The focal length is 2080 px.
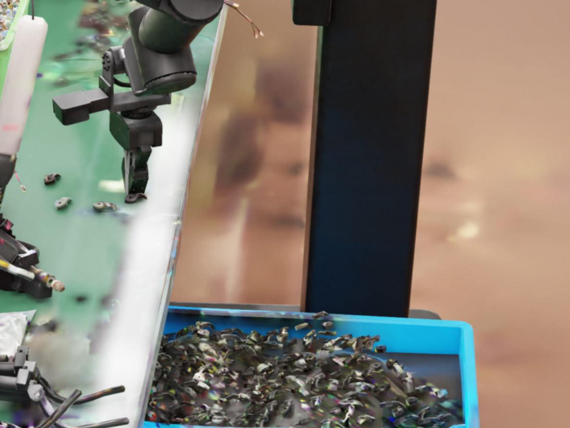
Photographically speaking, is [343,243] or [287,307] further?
[287,307]

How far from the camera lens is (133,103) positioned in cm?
307.5

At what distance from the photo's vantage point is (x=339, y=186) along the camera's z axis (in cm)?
343.9

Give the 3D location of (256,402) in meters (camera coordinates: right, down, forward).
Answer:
(-0.041, 0.270, 2.974)

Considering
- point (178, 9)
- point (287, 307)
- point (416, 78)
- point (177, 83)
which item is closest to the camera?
point (178, 9)

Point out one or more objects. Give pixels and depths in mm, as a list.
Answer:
- long whitish bar (4, 150): 2858 mm

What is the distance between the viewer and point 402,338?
3213 mm

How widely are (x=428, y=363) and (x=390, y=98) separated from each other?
1.494 ft

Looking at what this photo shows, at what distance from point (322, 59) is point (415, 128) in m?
0.195

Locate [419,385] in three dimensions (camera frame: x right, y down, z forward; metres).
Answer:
(0.200, 0.256, 3.103)

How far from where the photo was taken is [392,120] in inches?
133.28

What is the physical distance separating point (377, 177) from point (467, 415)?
591 millimetres

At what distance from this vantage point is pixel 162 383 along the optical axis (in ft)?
9.913

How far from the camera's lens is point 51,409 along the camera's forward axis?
102.51 inches

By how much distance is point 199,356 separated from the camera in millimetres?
3116

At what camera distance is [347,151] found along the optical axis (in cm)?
340.9

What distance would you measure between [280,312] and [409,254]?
0.369 meters

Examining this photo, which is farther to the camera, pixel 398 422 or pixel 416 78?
pixel 416 78
